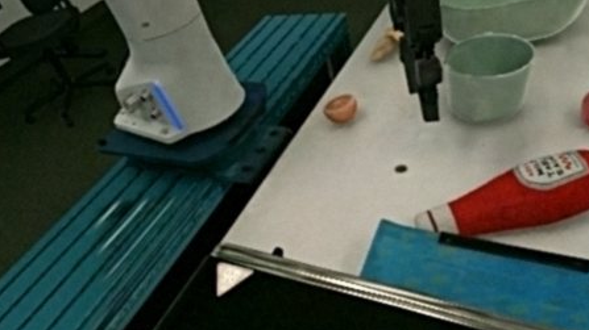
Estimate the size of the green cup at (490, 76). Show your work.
Real span: about 11.2 cm
Edge pixels: (447, 76), (529, 76)
Apparent span = 529 - 447 = 82 px
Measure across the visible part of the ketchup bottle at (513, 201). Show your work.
Real span: about 6.7 cm
Edge pixels: (505, 172), (522, 228)
Apparent span = sqrt((522 - 505)^2 + (228 - 172)^2) = 59 px
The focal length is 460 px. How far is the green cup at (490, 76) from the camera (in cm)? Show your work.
Depth = focal length * real span / apparent span = 460 * 11.2 / 82 = 62.8 cm
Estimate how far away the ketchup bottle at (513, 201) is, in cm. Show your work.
Depth = focal length * real span / apparent span = 460 * 6.7 / 59 = 52.2 cm
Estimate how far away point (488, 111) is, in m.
0.671
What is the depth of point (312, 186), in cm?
68.3
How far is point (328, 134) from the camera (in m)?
0.765
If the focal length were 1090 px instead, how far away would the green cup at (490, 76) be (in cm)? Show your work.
Depth = focal length * real span / apparent span = 1090 * 11.2 / 82 = 148.9 cm
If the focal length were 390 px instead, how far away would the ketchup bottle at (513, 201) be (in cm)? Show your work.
Depth = focal length * real span / apparent span = 390 * 6.7 / 59 = 44.3 cm
